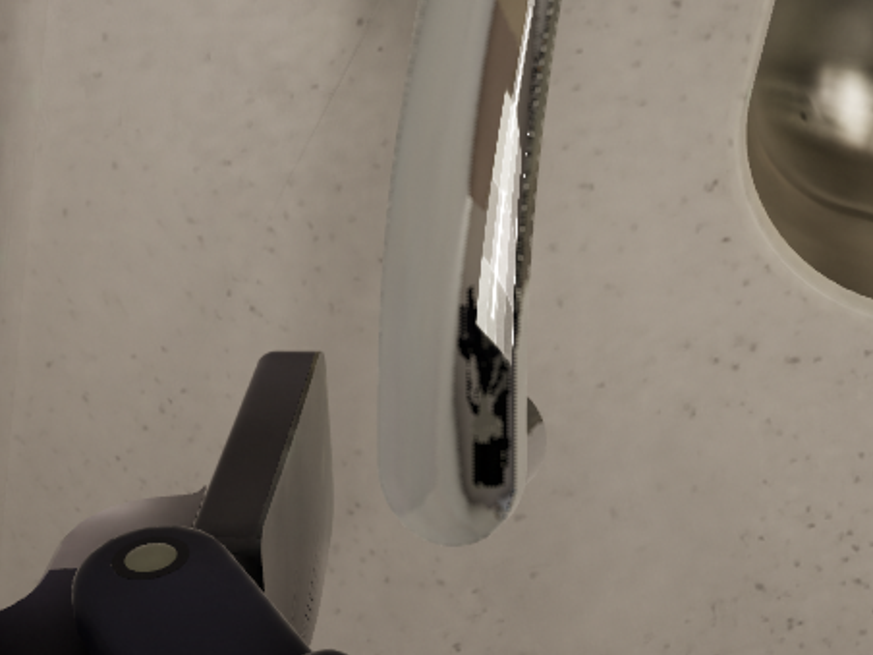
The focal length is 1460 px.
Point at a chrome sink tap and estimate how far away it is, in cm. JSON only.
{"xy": [460, 371], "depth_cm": 23.8}
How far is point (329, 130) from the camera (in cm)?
39.6
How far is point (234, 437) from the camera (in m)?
0.14
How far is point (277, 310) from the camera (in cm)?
41.6
